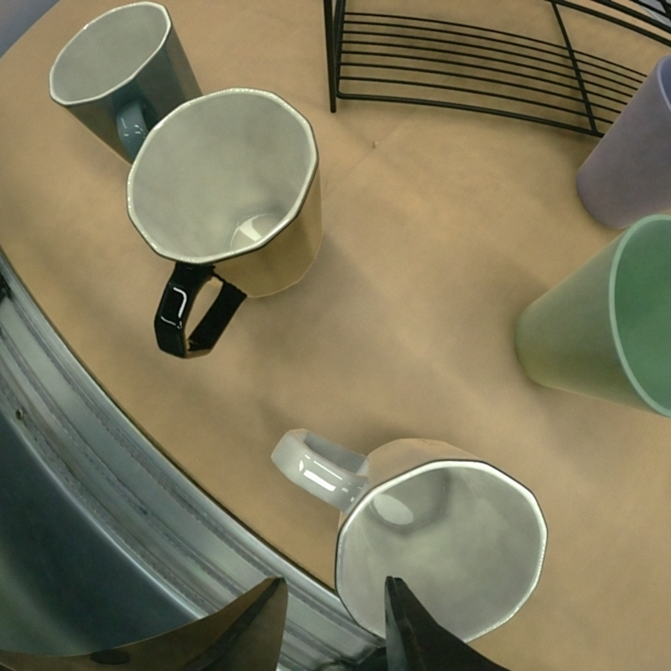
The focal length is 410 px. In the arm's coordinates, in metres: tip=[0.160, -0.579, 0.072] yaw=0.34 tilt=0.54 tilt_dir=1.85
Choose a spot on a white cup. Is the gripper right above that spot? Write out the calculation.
White cup: pixel (484, 563)
Where the gripper would land: (336, 539)
Gap right in the image: about 0.070 m
Gap up in the image: about -0.033 m
Image right, in the arm's axes = (cos(yaw), sin(yaw)) = (cos(0.34), sin(0.34)) = (0.943, 0.333)
Image up, in the arm's axes = (-sin(yaw), cos(yaw)) = (-0.333, 0.943)
Move = gap right * image right + gap up * image up = 0.070 * (0.943, 0.333) + (-0.033) * (-0.333, 0.943) = (0.077, -0.008) m
Target = tip + move = (0.160, -0.579) + (0.077, -0.008) = (0.237, -0.587) m
Distance to move = sqrt(0.077^2 + (-0.008)^2) = 0.077 m
Lined up (within 0.02 m)? 0.077 >= 0.02, so no
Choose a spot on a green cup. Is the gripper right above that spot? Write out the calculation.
Green cup: pixel (651, 326)
Where the gripper would land: (336, 539)
Gap right in the image: about 0.178 m
Gap up in the image: about 0.086 m
Image right, in the arm's axes = (cos(yaw), sin(yaw)) = (cos(0.34), sin(0.34)) = (0.943, 0.333)
Image up, in the arm's axes = (-sin(yaw), cos(yaw)) = (-0.333, 0.943)
Move = gap right * image right + gap up * image up = 0.178 * (0.943, 0.333) + 0.086 * (-0.333, 0.943) = (0.139, 0.140) m
Target = tip + move = (0.160, -0.579) + (0.139, 0.140) = (0.299, -0.439) m
Distance to move = sqrt(0.139^2 + 0.140^2) = 0.197 m
Lined up (within 0.02 m)? 0.197 >= 0.02, so no
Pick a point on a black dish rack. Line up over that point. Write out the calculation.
Black dish rack: pixel (331, 29)
Where the gripper would land: (336, 539)
Gap right in the image: about -0.010 m
Gap up in the image: about 0.255 m
Image right, in the arm's axes = (cos(yaw), sin(yaw)) = (cos(0.34), sin(0.34)) = (0.943, 0.333)
Image up, in the arm's axes = (-sin(yaw), cos(yaw)) = (-0.333, 0.943)
Move = gap right * image right + gap up * image up = -0.010 * (0.943, 0.333) + 0.255 * (-0.333, 0.943) = (-0.094, 0.237) m
Target = tip + move = (0.160, -0.579) + (-0.094, 0.237) = (0.066, -0.342) m
Distance to move = sqrt((-0.094)^2 + 0.237^2) = 0.255 m
Lined up before the move (within 0.02 m)? 0.255 >= 0.02, so no
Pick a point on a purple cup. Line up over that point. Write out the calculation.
Purple cup: pixel (648, 156)
Where the gripper would land: (336, 539)
Gap right in the image: about 0.174 m
Gap up in the image: about 0.181 m
Image right, in the arm's axes = (cos(yaw), sin(yaw)) = (cos(0.34), sin(0.34)) = (0.943, 0.333)
Image up, in the arm's axes = (-sin(yaw), cos(yaw)) = (-0.333, 0.943)
Move = gap right * image right + gap up * image up = 0.174 * (0.943, 0.333) + 0.181 * (-0.333, 0.943) = (0.104, 0.229) m
Target = tip + move = (0.160, -0.579) + (0.104, 0.229) = (0.264, -0.350) m
Distance to move = sqrt(0.104^2 + 0.229^2) = 0.252 m
Lined up before the move (within 0.02 m)? 0.252 >= 0.02, so no
